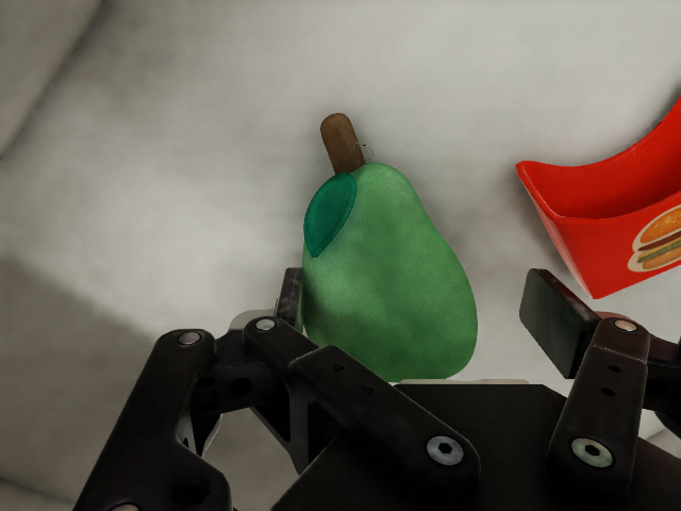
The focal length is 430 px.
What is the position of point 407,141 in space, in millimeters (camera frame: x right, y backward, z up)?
(25, -165, 44)

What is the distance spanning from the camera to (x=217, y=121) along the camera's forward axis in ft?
0.508

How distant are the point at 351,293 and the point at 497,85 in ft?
0.305

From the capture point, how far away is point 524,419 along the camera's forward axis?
0.086 m

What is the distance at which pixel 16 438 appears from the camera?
0.747 ft

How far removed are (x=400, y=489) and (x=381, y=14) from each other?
0.452ft

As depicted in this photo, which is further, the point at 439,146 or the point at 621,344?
the point at 439,146

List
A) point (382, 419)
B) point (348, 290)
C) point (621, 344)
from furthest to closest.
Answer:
point (348, 290), point (621, 344), point (382, 419)

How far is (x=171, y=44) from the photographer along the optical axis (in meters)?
0.141

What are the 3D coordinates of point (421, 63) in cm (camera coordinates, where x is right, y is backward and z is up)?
(2.9, -15.1, 6.7)

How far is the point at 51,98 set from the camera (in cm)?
14.6

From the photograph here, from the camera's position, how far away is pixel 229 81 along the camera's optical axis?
0.487 ft

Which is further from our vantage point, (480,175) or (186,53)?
(480,175)

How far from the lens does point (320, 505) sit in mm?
69

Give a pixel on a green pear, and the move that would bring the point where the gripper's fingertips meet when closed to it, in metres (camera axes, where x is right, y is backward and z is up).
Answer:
(365, 310), offset (-0.019, 0.032, -0.009)

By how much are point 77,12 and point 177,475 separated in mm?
125

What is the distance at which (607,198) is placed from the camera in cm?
18.0

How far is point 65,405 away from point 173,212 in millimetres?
128
